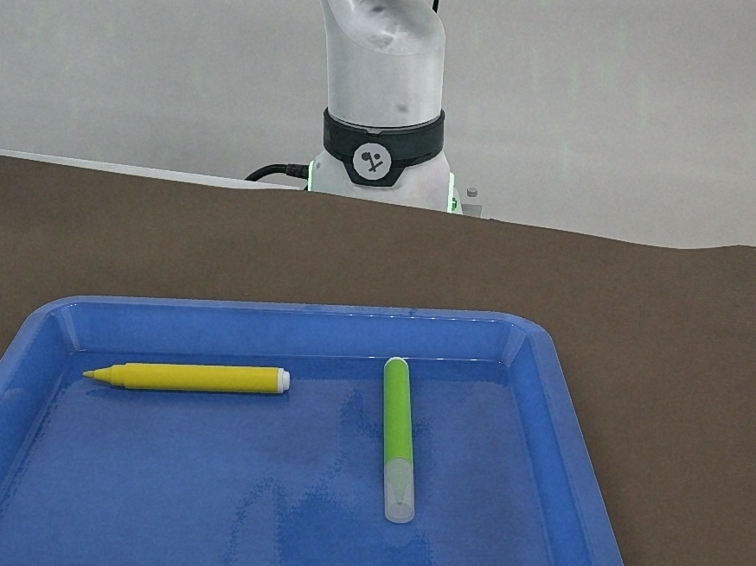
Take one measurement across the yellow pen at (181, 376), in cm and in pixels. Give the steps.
True size ≈ 12.7 cm
Opposite edges: (83, 374), (289, 380)
Size in the image = √((289 − 83)² + (380 − 374)²) = 206 px
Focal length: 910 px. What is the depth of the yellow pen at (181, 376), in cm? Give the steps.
Distance = focal length × true size ÷ size in the image = 910 × 12.7 ÷ 206 = 56.1 cm
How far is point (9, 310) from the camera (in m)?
0.642
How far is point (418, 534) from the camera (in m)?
0.453
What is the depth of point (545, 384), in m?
0.520
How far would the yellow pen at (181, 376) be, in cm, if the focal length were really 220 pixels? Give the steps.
Distance = focal length × true size ÷ size in the image = 220 × 12.7 ÷ 206 = 13.6 cm
